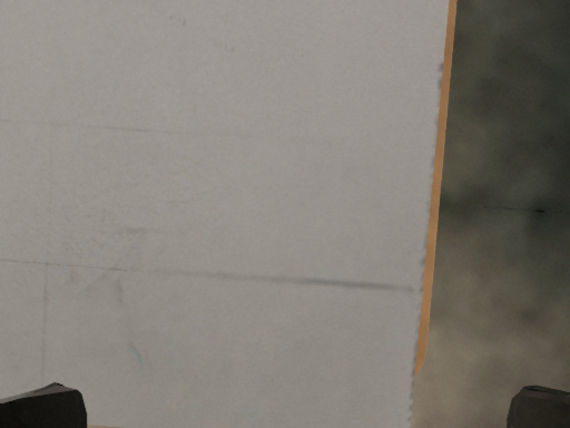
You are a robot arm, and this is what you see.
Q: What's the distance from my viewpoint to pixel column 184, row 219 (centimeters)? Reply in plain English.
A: Along the camera's viewing axis, pixel column 184, row 219 is 40.9 centimeters out.
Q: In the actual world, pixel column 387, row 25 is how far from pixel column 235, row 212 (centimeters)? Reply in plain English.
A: distance from pixel column 387, row 25 to pixel column 235, row 212 is roughly 15.3 centimeters
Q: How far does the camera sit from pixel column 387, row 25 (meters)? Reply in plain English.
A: The z-distance from the camera to pixel column 387, row 25 is 0.395 meters.
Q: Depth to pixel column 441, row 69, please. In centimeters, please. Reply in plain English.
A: The distance between the lens and pixel column 441, row 69 is 39.7 centimeters.
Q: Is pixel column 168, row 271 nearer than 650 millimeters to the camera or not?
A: Yes.
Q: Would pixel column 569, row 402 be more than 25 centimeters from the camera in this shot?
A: No.
